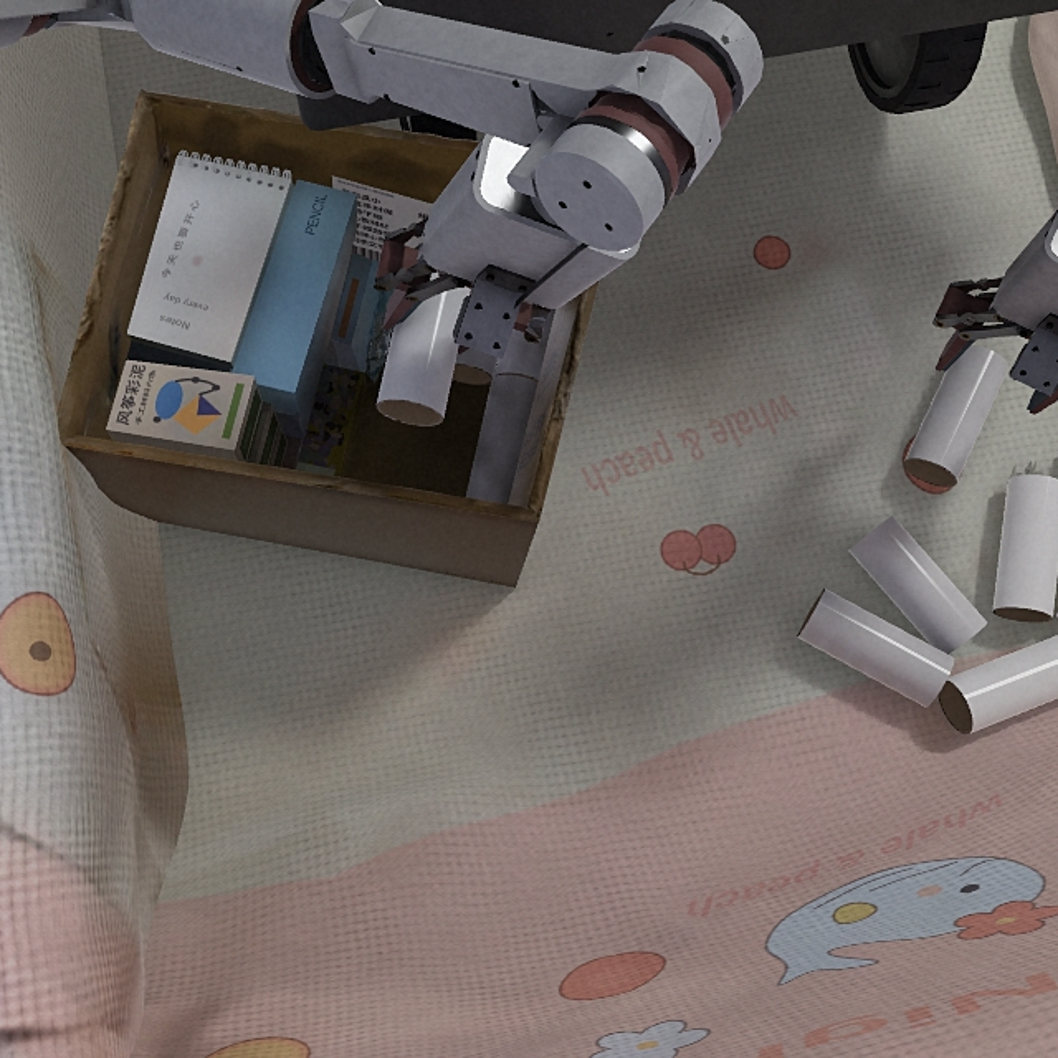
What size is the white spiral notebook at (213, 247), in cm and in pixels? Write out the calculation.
True size ≈ 14.1 cm
Edge pixels: (183, 355), (238, 160)
Size in the image = sqrt((238 - 183)^2 + (355 - 160)^2) = 203 px
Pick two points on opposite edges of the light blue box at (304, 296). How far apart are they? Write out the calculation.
True size ≈ 5.4 cm
Edge pixels: (261, 283), (333, 306)
Size in the image = sqrt((333 - 261)^2 + (306 - 283)^2) = 76 px
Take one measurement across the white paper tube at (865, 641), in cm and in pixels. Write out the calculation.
True size ≈ 10.3 cm
Edge pixels: (810, 611), (943, 684)
Size in the image = sqrt((943 - 810)^2 + (684 - 611)^2) = 152 px
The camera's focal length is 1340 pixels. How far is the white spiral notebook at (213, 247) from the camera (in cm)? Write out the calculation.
Distance = focal length * true size / size in the image = 1340 * 14.1 / 203 = 93.1 cm
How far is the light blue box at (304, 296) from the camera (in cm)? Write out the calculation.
Distance = focal length * true size / size in the image = 1340 * 5.4 / 76 = 95.2 cm
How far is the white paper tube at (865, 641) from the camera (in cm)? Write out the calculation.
Distance = focal length * true size / size in the image = 1340 * 10.3 / 152 = 90.8 cm
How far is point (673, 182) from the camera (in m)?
0.487
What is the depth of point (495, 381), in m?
0.996
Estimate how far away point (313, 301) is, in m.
0.893
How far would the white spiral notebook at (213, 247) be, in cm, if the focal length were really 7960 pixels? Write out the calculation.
Distance = focal length * true size / size in the image = 7960 * 14.1 / 203 = 552.9 cm
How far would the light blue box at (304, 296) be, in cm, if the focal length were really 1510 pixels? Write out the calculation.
Distance = focal length * true size / size in the image = 1510 * 5.4 / 76 = 107.3 cm
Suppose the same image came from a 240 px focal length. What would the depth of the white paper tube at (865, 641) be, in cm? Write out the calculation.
Distance = focal length * true size / size in the image = 240 * 10.3 / 152 = 16.3 cm
